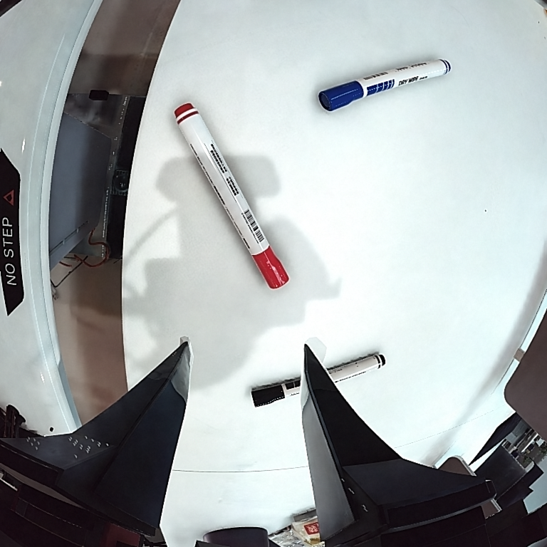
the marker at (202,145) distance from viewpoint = 152 mm
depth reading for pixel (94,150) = 495 mm
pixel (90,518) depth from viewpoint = 34 mm
